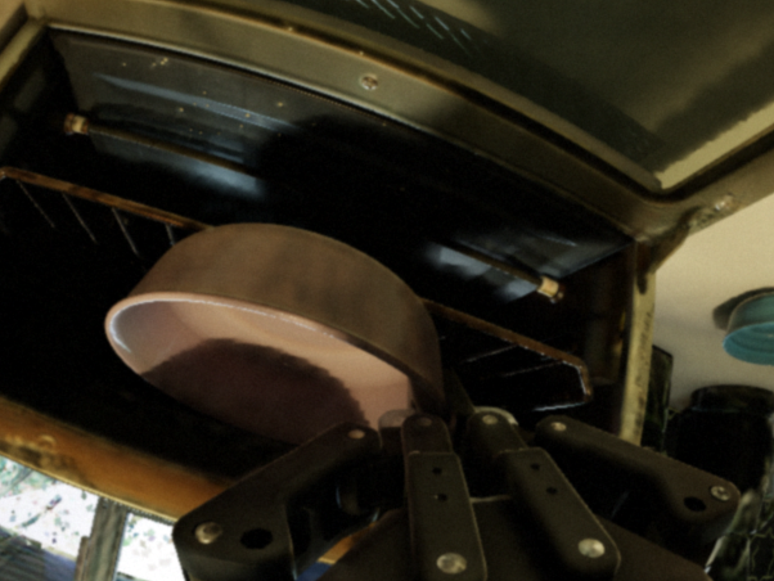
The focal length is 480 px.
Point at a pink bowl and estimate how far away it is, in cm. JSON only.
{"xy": [255, 342], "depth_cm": 20.6}
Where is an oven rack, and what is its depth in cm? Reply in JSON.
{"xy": [10, 172], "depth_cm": 15.9}
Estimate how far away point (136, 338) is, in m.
0.161
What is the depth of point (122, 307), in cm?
12.0
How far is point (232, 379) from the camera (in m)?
0.205
